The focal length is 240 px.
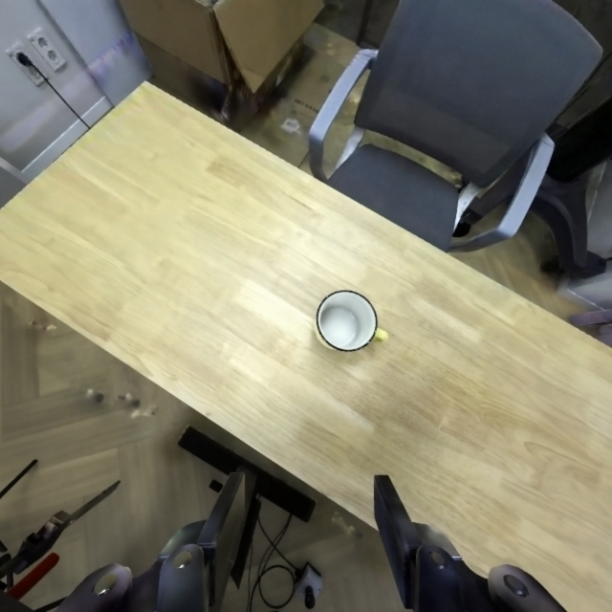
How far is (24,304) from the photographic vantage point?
107.5 centimetres

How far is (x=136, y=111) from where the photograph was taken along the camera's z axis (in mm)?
526

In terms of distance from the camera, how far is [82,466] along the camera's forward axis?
37.51 inches

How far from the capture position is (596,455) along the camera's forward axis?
430mm

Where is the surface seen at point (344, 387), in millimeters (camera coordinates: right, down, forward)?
(70, 147, 425)

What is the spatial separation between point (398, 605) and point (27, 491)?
151.3 cm

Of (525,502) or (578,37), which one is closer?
(525,502)

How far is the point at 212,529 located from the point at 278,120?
1760 millimetres

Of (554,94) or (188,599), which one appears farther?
(554,94)

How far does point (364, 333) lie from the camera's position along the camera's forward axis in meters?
0.390

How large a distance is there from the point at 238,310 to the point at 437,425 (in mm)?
415

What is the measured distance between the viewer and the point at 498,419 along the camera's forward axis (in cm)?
43.2

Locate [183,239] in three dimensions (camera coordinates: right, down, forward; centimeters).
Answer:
(-24.2, -13.1, 46.7)

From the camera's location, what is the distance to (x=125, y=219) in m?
0.467

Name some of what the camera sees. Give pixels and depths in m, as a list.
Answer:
- mug [353,325]: 0.441 m
- grey office chair [476,61]: 0.581 m

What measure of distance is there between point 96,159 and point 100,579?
27.04 inches

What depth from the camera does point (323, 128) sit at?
620mm

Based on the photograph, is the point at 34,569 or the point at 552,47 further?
the point at 552,47
